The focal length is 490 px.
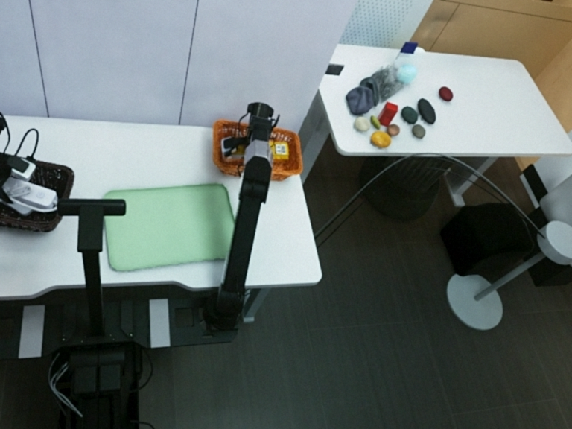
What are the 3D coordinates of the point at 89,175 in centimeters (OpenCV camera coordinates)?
(-59.0, -11.8, 148.3)

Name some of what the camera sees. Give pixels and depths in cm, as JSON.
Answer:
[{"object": "pale turquoise blob", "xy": [404, 72], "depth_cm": 208.2}, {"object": "red box", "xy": [386, 119], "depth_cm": 193.4}, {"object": "dark grey cloth", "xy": [363, 96], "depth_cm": 196.2}]

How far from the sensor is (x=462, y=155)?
202.9 centimetres

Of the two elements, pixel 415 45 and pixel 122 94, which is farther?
pixel 415 45

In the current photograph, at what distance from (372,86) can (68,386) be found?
5.253 ft

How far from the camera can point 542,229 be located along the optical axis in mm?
2061

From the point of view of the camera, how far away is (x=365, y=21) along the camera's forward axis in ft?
7.40

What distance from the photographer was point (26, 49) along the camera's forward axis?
1.33 m

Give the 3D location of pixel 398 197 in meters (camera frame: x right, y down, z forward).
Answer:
(0.581, -0.087, 2.556)

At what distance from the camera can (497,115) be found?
7.265 feet

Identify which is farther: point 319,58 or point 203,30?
point 319,58

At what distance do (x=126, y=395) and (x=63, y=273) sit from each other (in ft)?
1.77

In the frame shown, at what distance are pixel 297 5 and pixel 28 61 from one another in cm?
75.9

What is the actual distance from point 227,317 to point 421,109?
1.23 meters

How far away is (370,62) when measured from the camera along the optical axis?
2.16 m

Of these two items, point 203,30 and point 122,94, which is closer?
point 203,30

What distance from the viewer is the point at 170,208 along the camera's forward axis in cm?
149.3

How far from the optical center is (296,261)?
1524 mm
